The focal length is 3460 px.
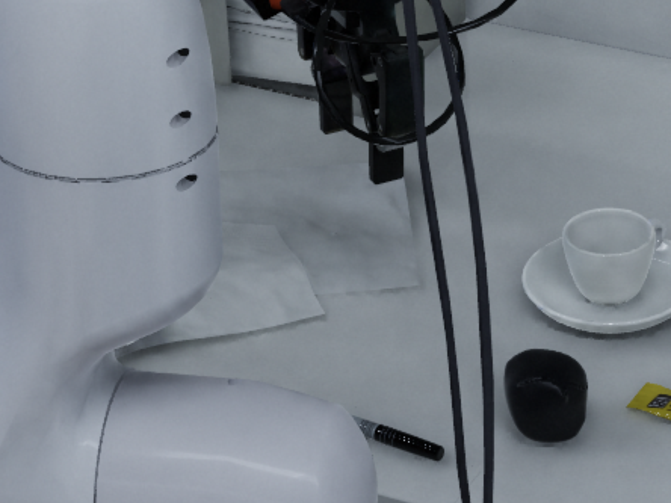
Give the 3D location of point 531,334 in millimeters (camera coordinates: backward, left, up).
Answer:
(-2351, -133, -56)

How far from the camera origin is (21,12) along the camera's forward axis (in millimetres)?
1596

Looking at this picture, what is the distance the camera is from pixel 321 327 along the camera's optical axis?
2.37 metres

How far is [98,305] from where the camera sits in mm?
1643

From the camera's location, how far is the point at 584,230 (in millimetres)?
2374

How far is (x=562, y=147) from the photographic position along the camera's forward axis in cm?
256.0

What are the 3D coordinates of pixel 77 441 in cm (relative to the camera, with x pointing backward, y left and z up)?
(-169.8, 12.7, -9.4)

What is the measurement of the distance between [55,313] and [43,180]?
0.231 feet

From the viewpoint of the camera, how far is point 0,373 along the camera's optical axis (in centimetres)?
168.1

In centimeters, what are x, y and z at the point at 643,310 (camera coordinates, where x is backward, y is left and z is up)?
(-235.6, -20.9, -4.0)

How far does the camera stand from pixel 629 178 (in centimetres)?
251.7

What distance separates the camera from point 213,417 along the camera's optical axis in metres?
1.70

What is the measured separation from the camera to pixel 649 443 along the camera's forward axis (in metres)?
2.24
